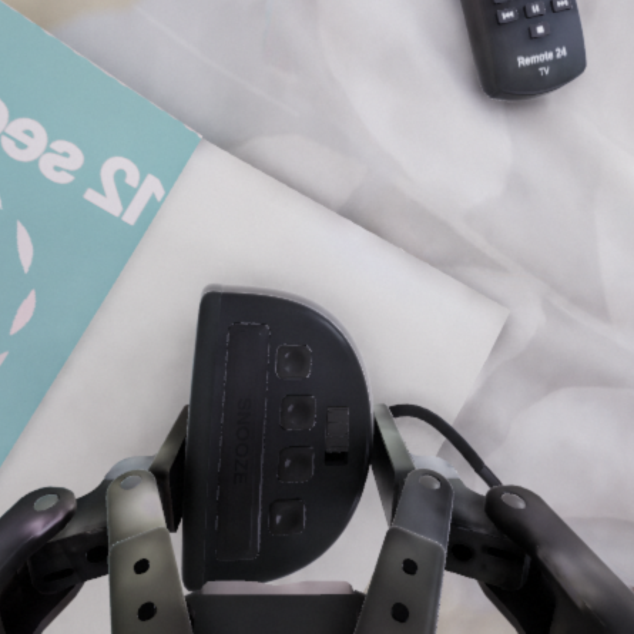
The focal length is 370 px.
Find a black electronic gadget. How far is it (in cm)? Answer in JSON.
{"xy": [315, 409], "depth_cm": 11.8}
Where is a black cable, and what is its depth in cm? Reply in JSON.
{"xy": [430, 419], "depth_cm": 14.6}
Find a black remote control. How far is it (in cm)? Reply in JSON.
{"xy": [530, 64], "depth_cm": 18.3}
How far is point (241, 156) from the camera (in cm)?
19.8
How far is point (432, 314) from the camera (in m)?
0.172
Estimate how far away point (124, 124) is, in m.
0.165
